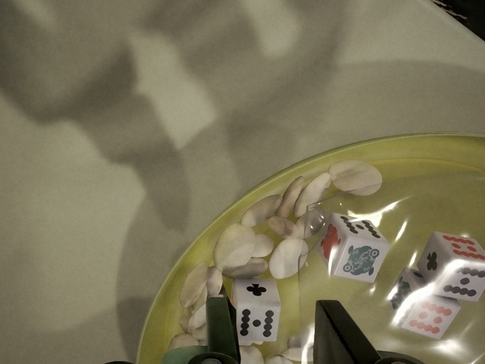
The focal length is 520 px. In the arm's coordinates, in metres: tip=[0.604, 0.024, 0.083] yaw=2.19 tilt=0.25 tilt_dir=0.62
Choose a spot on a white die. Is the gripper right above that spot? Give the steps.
White die: at (258, 314)
Spot straight below the gripper: (258, 273)
Error right in the picture ≈ -0.001 m
Error up in the picture ≈ -0.007 m
Picture right, in the arm's axes = (cos(yaw), sin(yaw)) = (cos(2.19), sin(2.19)) = (-0.580, 0.814)
Picture up, in the arm's axes = (-sin(yaw), cos(yaw)) = (-0.814, -0.580)
Move = error right × picture right + error up × picture up = -0.001 × (-0.580, 0.814) + (-0.007) × (-0.814, -0.580) = (0.006, 0.003) m
Target = tip + move = (0.604, 0.024) + (0.006, 0.003) = (0.610, 0.027) m
Distance to move = √(0.006² + 0.003²) = 0.007 m
Lined up (within 0.02 m)? 0.007 < 0.02, so yes
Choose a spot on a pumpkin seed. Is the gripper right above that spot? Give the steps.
Pumpkin seed: at (226, 253)
Spot straight below the gripper: (258, 273)
Error right in the picture ≈ -0.012 m
Error up in the picture ≈ 0.010 m
Picture right, in the arm's axes = (cos(yaw), sin(yaw)) = (cos(2.19), sin(2.19)) = (-0.580, 0.814)
Picture up, in the arm's axes = (-sin(yaw), cos(yaw)) = (-0.814, -0.580)
Move = error right × picture right + error up × picture up = -0.012 × (-0.580, 0.814) + 0.010 × (-0.814, -0.580) = (-0.001, -0.016) m
Target = tip + move = (0.604, 0.024) + (-0.001, -0.016) = (0.603, 0.008) m
Distance to move = √((-0.001)² + (-0.016)²) = 0.016 m
Lined up (within 0.02 m)? 0.016 < 0.02, so yes
